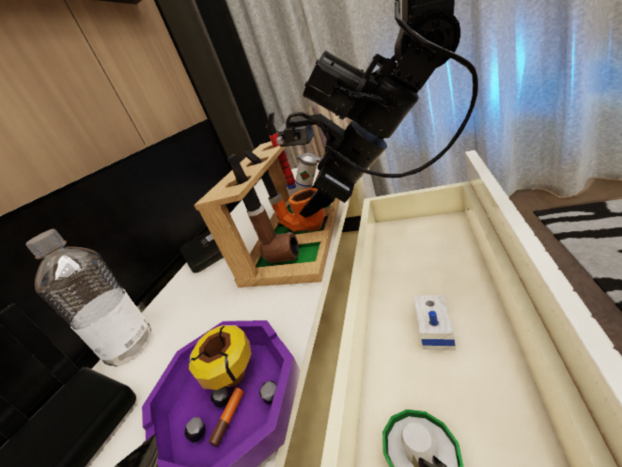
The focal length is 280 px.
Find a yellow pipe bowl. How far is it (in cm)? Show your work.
Pixel: (219, 367)
Edges: (204, 335), (239, 381)
Size in the image = sqrt((239 - 204)^2 + (381 - 335)^2) = 58 px
Real size ≈ 5.4 cm
Distance from the camera = focal length * real size / size in the image = 280 * 5.4 / 58 = 26.1 cm
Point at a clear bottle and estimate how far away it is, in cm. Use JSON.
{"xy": [63, 286], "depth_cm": 30.3}
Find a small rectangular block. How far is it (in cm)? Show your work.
Pixel: (431, 334)
Edges: (430, 295), (439, 349)
Size in the image = sqrt((439 - 430)^2 + (349 - 295)^2) = 55 px
Real size ≈ 6.9 cm
Distance from the camera = focal length * real size / size in the image = 280 * 6.9 / 55 = 35.1 cm
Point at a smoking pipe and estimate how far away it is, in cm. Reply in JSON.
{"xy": [273, 250], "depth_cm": 40.6}
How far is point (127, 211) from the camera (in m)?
0.507
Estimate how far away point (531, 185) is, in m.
1.033
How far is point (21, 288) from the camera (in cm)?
36.1
